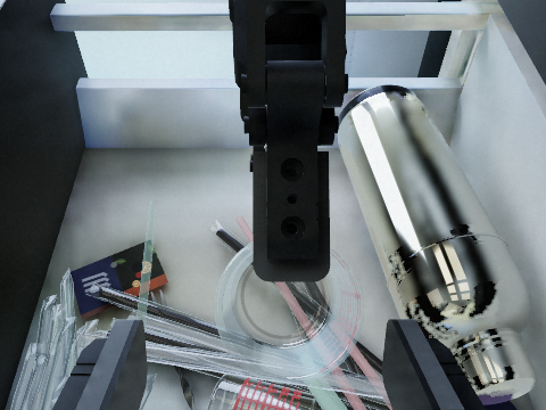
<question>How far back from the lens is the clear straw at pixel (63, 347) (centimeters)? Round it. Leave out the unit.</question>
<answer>30</answer>
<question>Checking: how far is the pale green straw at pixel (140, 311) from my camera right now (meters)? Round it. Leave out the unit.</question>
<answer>0.32</answer>
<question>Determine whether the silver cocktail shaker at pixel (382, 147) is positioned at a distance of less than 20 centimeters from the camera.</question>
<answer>No</answer>
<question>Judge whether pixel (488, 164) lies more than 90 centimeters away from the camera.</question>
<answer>No</answer>
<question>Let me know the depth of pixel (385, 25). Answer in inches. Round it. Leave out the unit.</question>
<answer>15</answer>
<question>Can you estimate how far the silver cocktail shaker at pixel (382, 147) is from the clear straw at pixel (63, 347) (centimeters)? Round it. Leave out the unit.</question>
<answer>24</answer>
